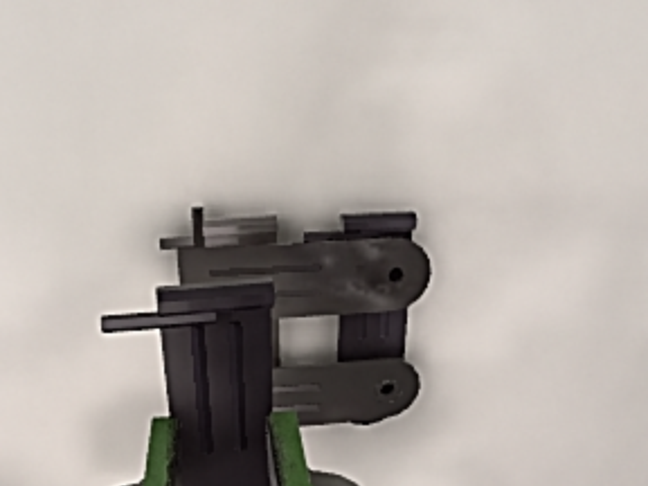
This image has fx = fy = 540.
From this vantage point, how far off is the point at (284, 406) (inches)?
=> 8.8 inches
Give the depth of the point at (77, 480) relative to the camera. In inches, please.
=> 9.0 inches
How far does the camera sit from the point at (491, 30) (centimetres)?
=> 20.7 centimetres
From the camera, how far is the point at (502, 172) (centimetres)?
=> 22.4 centimetres
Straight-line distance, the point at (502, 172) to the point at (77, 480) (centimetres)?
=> 24.4 centimetres
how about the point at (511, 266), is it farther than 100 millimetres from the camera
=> yes
